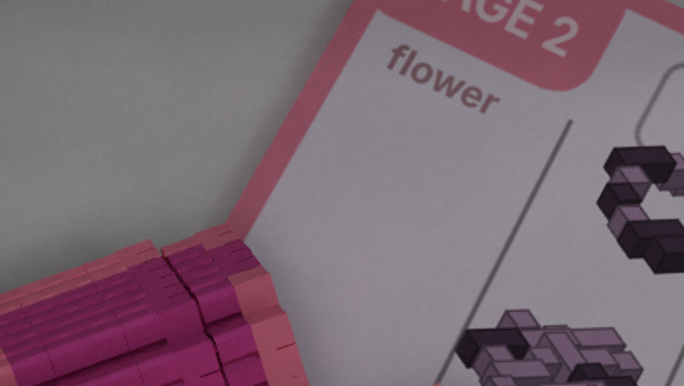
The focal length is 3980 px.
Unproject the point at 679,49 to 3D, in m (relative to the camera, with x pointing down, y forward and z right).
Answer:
(-0.019, 0.529, 0.045)

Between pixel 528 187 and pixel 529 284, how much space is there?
0.044 feet

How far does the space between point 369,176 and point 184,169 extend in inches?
0.98

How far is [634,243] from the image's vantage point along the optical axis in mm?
518

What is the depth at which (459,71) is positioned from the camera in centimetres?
52.8

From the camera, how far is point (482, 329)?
51.4 centimetres

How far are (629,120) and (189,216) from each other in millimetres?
59

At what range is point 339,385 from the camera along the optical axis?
1.677ft

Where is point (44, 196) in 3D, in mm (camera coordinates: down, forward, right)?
(0, 525, -39)

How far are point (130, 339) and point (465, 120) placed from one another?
0.216 feet

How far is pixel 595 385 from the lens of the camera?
1.675ft

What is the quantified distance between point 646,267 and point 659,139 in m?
0.018

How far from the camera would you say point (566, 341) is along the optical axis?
513 millimetres

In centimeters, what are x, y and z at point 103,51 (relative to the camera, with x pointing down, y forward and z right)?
(-1.9, 53.3, -3.2)

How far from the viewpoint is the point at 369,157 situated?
52.3cm

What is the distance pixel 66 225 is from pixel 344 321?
0.039 meters

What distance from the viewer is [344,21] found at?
531mm

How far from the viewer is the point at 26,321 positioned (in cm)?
49.3
